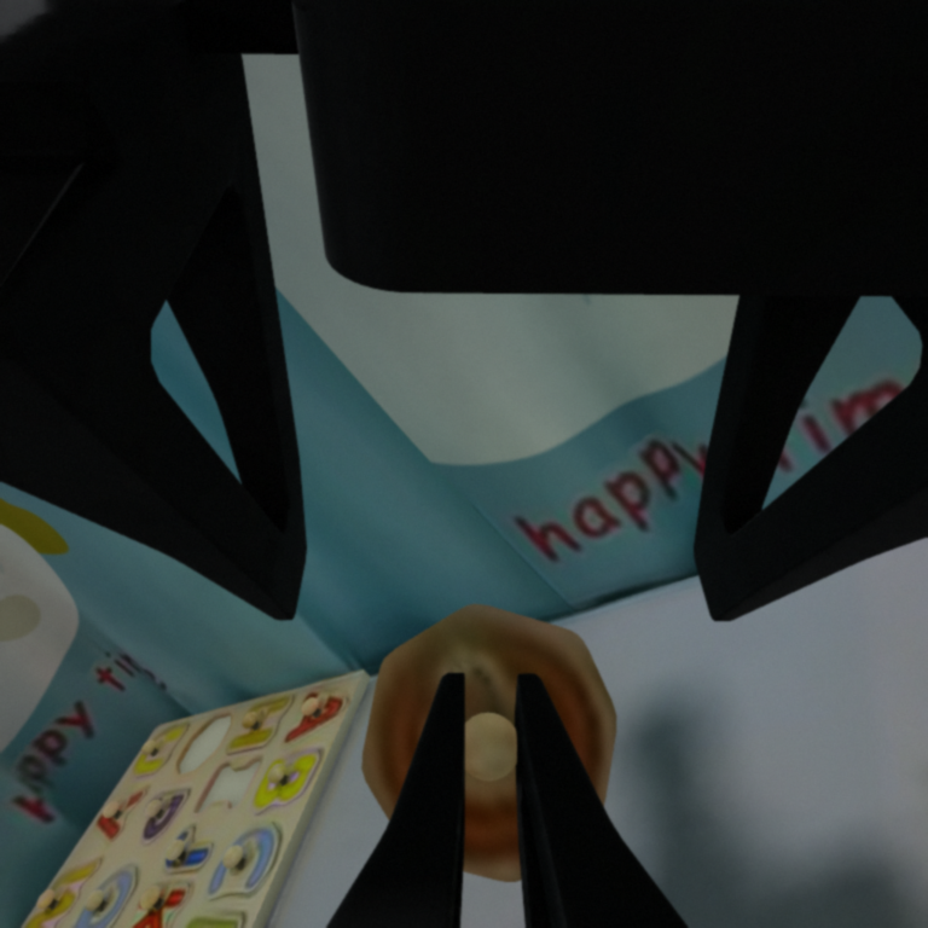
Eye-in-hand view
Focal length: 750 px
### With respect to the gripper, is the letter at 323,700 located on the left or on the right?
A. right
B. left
B

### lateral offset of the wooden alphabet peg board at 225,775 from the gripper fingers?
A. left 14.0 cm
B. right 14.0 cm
A

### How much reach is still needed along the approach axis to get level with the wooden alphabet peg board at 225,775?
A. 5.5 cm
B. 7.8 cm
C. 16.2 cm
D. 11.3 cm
C

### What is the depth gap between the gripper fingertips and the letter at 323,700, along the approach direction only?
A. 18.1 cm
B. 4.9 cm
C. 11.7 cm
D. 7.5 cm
A

